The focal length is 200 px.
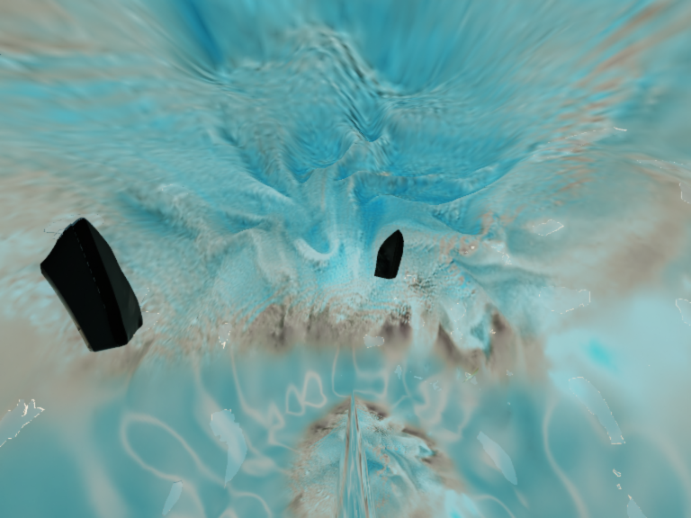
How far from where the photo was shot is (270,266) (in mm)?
107

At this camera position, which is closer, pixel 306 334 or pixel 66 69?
pixel 66 69

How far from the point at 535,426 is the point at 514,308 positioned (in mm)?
39

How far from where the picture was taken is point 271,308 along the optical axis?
0.108m

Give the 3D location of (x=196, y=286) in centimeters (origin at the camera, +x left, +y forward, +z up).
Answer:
(5.3, 7.3, -1.0)

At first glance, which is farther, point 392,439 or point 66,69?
point 392,439

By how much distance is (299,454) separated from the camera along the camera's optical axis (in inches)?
2.72

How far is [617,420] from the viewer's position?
5.1 cm

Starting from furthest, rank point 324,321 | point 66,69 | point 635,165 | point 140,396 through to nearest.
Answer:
point 324,321
point 140,396
point 635,165
point 66,69

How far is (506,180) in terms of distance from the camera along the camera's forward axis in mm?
63

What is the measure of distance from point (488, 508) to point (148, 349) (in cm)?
11.2

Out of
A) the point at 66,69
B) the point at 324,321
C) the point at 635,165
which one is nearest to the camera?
the point at 66,69

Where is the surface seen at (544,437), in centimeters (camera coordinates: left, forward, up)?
(-6.2, 6.3, -5.6)

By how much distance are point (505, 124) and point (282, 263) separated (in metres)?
0.100

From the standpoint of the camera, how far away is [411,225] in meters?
0.099

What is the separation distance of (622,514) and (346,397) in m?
0.077

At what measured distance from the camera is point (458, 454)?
6.8 cm

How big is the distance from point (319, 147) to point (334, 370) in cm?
10.2

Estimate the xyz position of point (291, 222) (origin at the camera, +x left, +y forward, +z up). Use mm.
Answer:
(24, 91, 16)

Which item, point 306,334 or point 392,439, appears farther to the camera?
point 306,334

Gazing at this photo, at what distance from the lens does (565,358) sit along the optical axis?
65mm

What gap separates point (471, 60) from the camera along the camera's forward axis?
0.092ft

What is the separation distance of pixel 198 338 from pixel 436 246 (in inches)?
4.60
